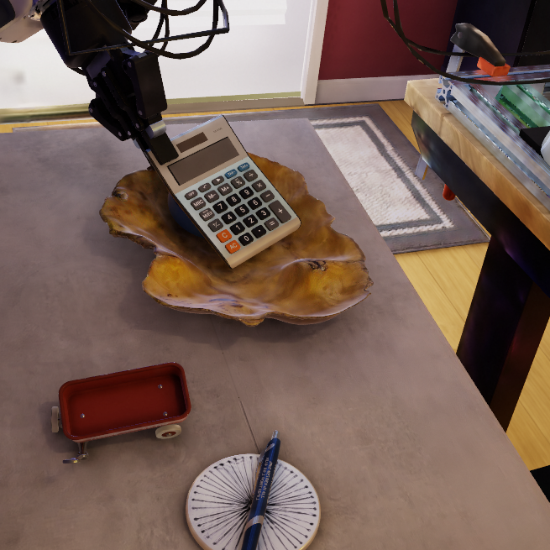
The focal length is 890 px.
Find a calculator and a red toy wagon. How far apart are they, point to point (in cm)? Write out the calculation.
Calculator: pixel (238, 191), depth ≈ 90.3 cm
Red toy wagon: pixel (118, 411), depth ≈ 71.7 cm
Difference across the image ≈ 21.7 cm
Depth difference = 90.3 - 71.7 = 18.6 cm
Straight-line distance = sqrt(difference across the image^2 + depth difference^2) = sqrt(21.7^2 + 18.6^2) = 28.6 cm
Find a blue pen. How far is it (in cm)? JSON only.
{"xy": [261, 485], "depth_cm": 68.8}
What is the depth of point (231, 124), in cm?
115.1
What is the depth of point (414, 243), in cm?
230.5
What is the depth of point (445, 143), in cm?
121.3
